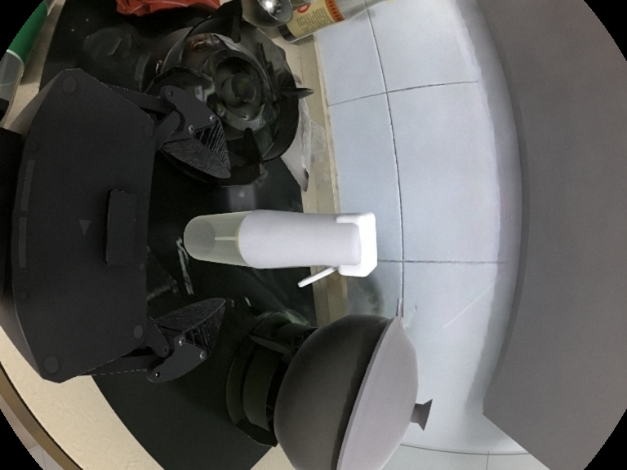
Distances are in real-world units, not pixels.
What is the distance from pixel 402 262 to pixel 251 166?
333 mm

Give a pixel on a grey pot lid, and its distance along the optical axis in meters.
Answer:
(367, 434), 0.182 meters

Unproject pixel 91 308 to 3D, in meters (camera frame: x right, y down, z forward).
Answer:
(-0.059, 0.020, 0.045)

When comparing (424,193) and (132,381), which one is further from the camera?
(424,193)

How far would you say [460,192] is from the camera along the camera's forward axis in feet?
1.196

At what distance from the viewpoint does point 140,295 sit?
66mm

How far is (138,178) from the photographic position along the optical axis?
0.064 meters

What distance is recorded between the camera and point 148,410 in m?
0.177

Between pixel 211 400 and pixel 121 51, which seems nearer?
pixel 121 51

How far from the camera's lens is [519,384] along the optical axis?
0.278 m

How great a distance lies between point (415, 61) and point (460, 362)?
60.5 centimetres

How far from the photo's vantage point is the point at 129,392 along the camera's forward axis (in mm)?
164

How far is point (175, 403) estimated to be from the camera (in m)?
0.207

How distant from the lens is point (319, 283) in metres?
0.502

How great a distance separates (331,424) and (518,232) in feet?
1.322

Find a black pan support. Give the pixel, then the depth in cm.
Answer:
[281,83], 32.1 cm

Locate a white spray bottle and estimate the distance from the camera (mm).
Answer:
(214, 244), 206 mm

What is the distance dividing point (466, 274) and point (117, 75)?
57.3 cm

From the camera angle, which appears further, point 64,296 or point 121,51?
point 121,51

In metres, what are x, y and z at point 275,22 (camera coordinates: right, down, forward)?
(-0.061, -0.340, 0.289)
